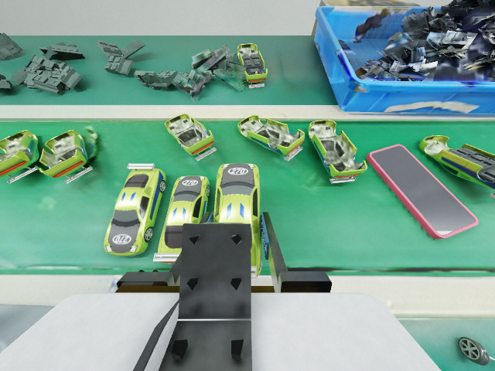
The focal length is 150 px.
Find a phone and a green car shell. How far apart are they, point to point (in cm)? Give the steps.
Phone: at (404, 180), depth ≈ 26.6 cm
Green car shell: at (199, 141), depth ≈ 25.9 cm
Difference across the image ≈ 36.5 cm
Depth difference = 26.6 - 25.9 = 0.7 cm
Straight-line distance = √(difference across the image² + depth difference²) = √(36.5² + 0.7²) = 36.5 cm
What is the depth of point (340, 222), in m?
0.243
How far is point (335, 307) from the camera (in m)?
0.063
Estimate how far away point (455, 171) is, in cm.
26.8
